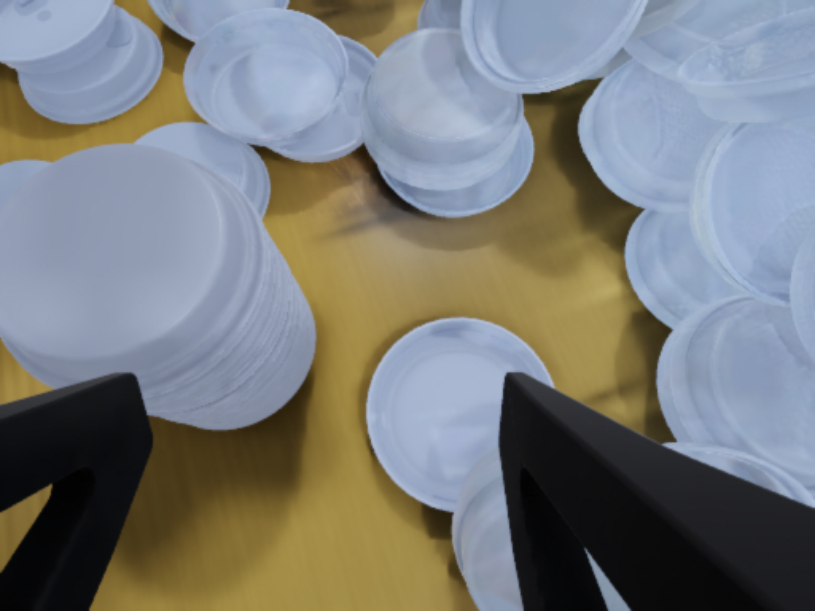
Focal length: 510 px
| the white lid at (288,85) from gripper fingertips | 246mm |
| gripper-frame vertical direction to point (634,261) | Down |
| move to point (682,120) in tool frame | Right by 144mm / up by 25mm / forward by 189mm |
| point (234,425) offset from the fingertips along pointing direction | 119mm |
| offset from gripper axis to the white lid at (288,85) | Left by 52mm / up by 38mm |
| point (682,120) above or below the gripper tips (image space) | Above |
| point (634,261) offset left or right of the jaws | Right by 129mm |
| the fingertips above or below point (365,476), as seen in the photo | Above |
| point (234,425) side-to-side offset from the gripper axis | Left by 66mm |
